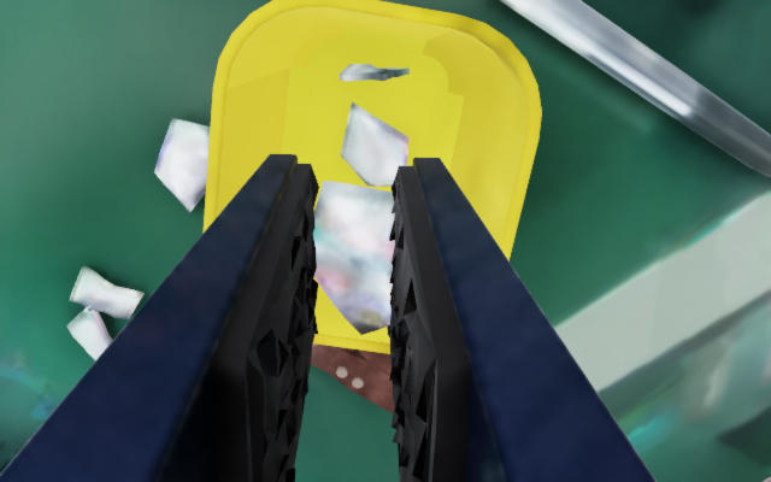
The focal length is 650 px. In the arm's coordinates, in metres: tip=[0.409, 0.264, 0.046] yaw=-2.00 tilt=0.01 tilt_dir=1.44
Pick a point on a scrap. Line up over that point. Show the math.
Scrap: at (84, 327)
Going straight down, the gripper lands at: (361, 143)
Offset right in the picture ≈ -0.075 m
Offset up in the picture ≈ -0.053 m
Picture right, in the arm's axes = (cos(yaw), sin(yaw)) = (cos(-2.00), sin(-2.00)) = (-0.416, -0.909)
Picture up, in the arm's axes = (-sin(yaw), cos(yaw)) = (0.909, -0.416)
Move = offset right × picture right + offset up × picture up = -0.075 × (-0.416, -0.909) + (-0.053) × (0.909, -0.416) = (-0.017, 0.090) m
Target = tip + move = (0.409, 0.264) + (-0.017, 0.090) = (0.392, 0.354) m
Length of the move = √((-0.017)² + 0.090²) = 0.092 m
Lined up to begin with (within 0.02 m)? 0.092 ≥ 0.02, so no
